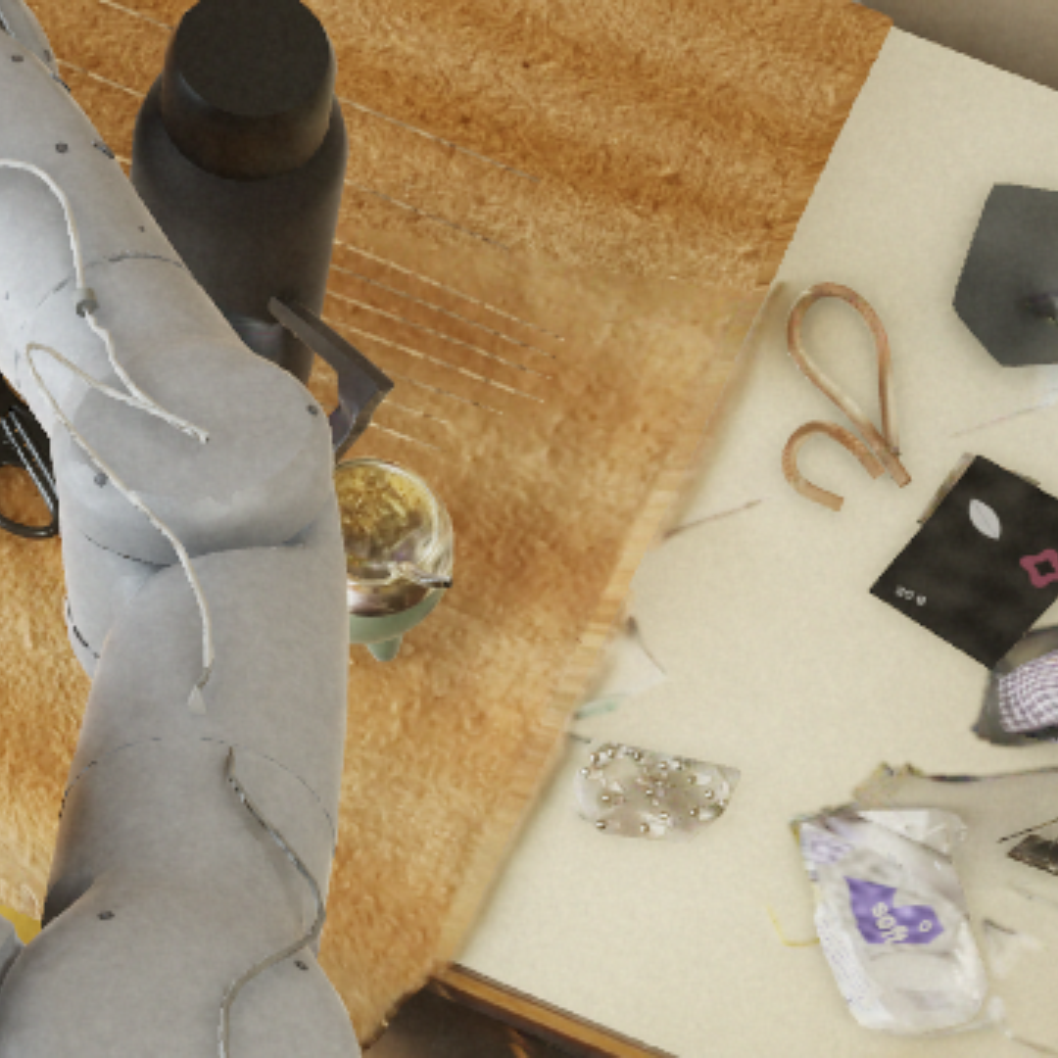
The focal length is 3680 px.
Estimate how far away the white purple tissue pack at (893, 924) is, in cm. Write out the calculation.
True size ≈ 11.1 cm
Endpoints: (863, 811), (924, 1034)
Size in pixels = √((924 - 863)² + (1034 - 811)²) = 231 px
Depth = focal length · true size / size in pixels = 3680 · 11.1 / 231 = 176.8 cm
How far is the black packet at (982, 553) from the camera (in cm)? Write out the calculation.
True size ≈ 7.4 cm
Endpoints: (931, 512), (1048, 607)
Size in pixels = √((1048 - 931)² + (607 - 512)²) = 151 px
Depth = focal length · true size / size in pixels = 3680 · 7.4 / 151 = 180.3 cm
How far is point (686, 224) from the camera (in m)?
1.885
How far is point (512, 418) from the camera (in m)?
1.828
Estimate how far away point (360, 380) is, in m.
1.652
